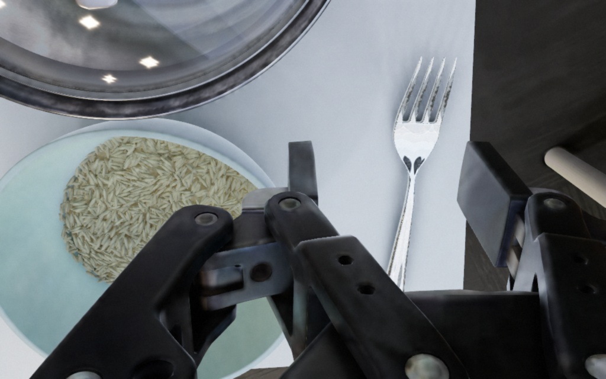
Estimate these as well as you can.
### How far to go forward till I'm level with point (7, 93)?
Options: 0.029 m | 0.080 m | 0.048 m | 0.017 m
0.029 m

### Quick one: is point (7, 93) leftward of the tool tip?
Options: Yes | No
Yes

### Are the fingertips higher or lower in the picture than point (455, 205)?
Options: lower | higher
higher

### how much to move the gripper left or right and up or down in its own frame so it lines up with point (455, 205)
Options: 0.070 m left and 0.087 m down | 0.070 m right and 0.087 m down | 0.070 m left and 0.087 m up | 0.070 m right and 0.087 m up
0.070 m right and 0.087 m down

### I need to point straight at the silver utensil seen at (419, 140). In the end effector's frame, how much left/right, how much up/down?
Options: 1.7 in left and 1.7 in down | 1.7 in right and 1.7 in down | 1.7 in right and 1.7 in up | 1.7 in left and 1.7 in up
1.7 in right and 1.7 in down

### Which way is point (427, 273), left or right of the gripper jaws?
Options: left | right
right

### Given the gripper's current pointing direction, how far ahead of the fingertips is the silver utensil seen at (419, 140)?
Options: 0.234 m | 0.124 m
0.124 m

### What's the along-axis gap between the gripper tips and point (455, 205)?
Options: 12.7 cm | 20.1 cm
12.7 cm

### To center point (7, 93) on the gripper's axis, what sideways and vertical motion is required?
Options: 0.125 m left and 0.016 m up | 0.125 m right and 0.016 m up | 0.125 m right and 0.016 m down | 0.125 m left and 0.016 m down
0.125 m left and 0.016 m up

